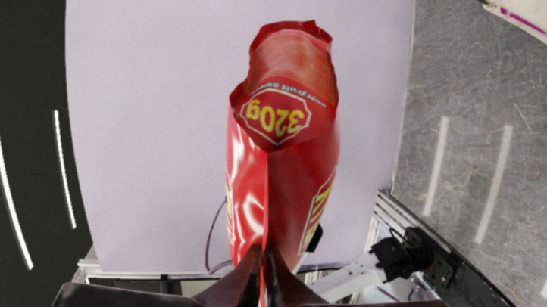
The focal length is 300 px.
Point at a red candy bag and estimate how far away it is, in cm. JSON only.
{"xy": [280, 96], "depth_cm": 11.5}
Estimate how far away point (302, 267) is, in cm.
100.3
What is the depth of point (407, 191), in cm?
74.0
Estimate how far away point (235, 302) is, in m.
0.074
